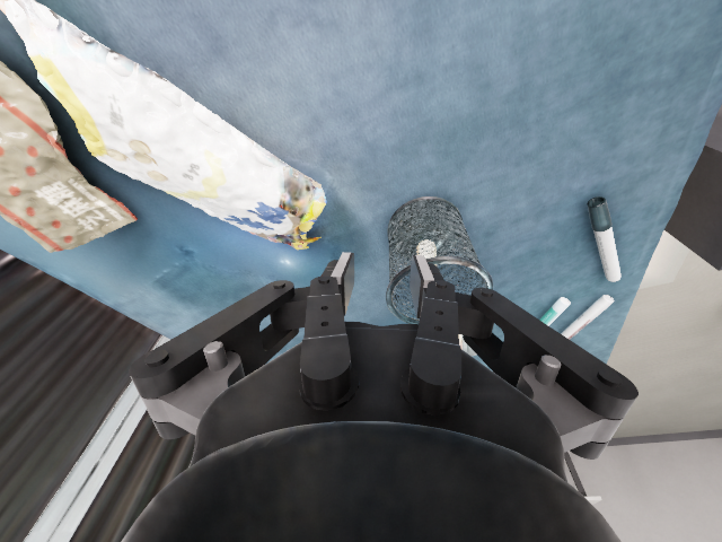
- the black capped marker at x=610, y=256 camera range: 274 mm
- relative depth pixel x=82, y=268 wrt pixel x=524, y=63: 182 mm
- point-to-point distance pixel x=424, y=404–the black capped marker at x=610, y=256: 350 mm
- far object the black mesh pen holder at x=422, y=218 vs pixel x=378, y=356: the black mesh pen holder at x=422, y=218
- depth at pixel x=475, y=114: 201 mm
- farther target (pixel x=597, y=183, pixel x=522, y=87): pixel x=597, y=183
- pixel x=424, y=404 depth from viewpoint: 58 mm
